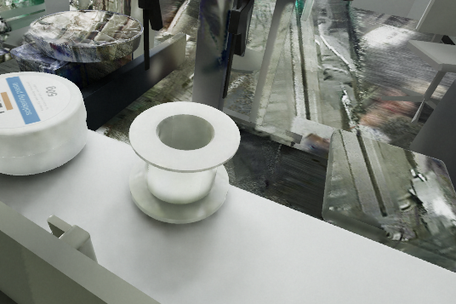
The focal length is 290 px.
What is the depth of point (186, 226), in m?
0.136
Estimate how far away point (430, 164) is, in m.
1.063
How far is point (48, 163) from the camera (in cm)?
14.9
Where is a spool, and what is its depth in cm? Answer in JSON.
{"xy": [207, 140], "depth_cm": 15.0}
